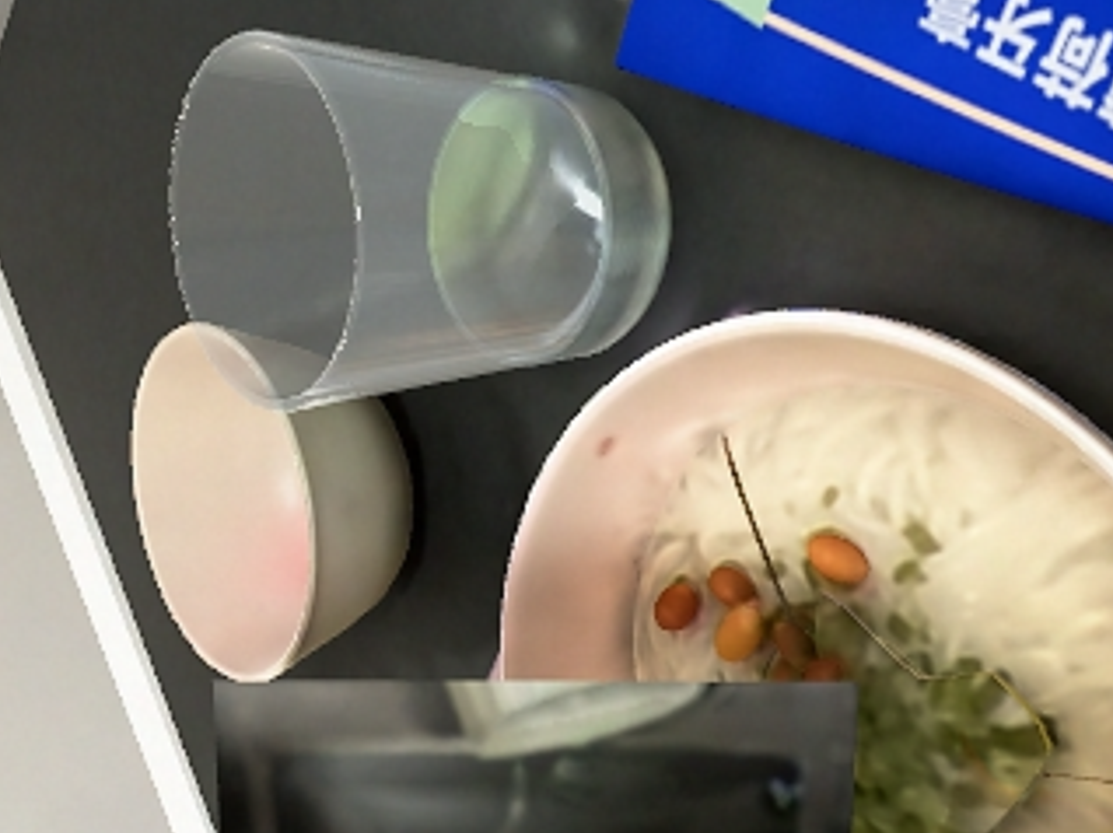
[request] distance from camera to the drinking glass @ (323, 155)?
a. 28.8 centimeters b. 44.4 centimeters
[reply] a. 28.8 centimeters
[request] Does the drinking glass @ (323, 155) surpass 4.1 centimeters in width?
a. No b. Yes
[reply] b. Yes
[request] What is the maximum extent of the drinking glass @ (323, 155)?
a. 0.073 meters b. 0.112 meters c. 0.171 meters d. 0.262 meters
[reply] b. 0.112 meters
